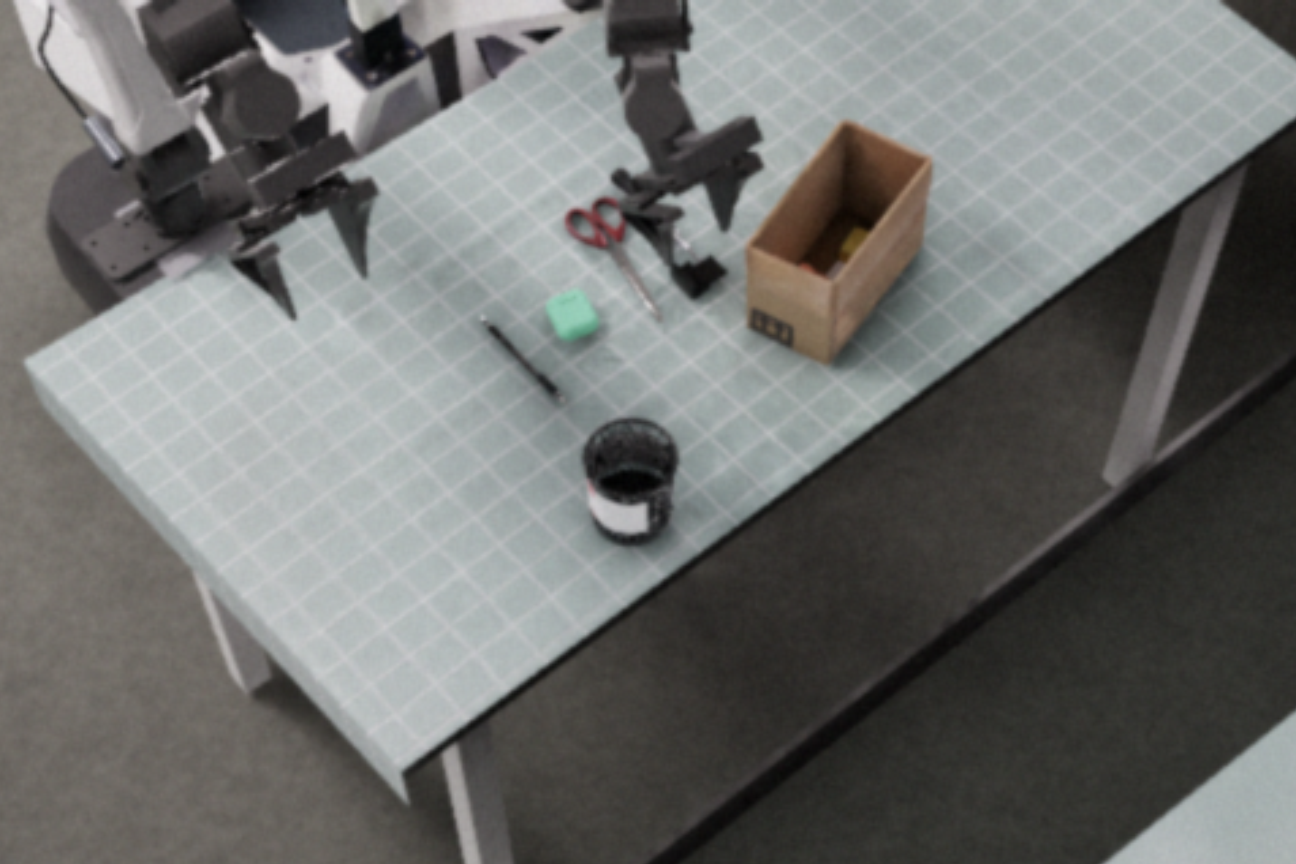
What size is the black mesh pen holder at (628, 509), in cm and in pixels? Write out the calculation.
Real size ≈ 12.2 cm
Edge pixels: (630, 418), (630, 546)
Size in the image = 546 − 418 = 128 px
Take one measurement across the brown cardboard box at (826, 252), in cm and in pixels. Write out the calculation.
Real size ≈ 23.6 cm
Edge pixels: (763, 335), (909, 146)
Size in the image = √((909 − 763)² + (335 − 146)²) = 239 px
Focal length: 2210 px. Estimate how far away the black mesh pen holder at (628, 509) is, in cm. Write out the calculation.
Depth = focal length × real size / size in the image = 2210 × 12.2 / 128 = 210.6 cm
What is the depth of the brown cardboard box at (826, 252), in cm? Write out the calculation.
Depth = focal length × real size / size in the image = 2210 × 23.6 / 239 = 218.2 cm
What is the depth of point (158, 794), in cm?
281.2
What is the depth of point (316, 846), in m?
2.768
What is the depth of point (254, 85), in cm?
182.3
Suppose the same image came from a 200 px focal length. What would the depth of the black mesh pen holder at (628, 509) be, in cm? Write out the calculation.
Depth = focal length × real size / size in the image = 200 × 12.2 / 128 = 19.1 cm
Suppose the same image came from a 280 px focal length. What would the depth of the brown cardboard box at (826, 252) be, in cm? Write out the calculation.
Depth = focal length × real size / size in the image = 280 × 23.6 / 239 = 27.6 cm
